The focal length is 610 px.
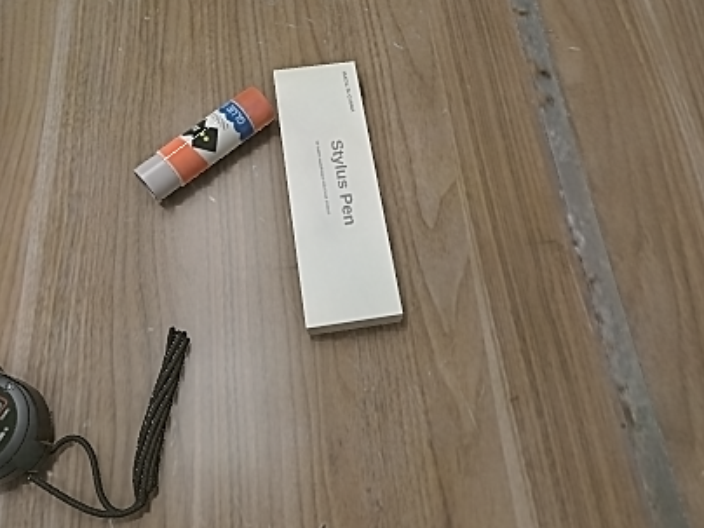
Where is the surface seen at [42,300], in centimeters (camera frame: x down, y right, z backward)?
(2.3, -18.9, -38.0)

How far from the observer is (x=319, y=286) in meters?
0.365

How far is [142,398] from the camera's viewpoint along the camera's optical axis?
1.171ft

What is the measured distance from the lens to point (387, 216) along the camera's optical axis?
40.1 cm

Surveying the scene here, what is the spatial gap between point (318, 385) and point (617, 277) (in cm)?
20.2

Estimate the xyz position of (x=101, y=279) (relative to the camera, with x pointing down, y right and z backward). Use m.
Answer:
(0.010, -0.155, -0.385)

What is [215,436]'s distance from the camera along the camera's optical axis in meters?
0.348

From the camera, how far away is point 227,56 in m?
0.452

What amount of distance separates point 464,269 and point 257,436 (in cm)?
16.2

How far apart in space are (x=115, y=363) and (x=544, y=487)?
25.7 cm

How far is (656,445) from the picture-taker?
344 mm

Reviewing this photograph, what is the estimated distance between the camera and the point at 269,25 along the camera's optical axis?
464 mm

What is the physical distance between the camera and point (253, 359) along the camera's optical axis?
36.5cm
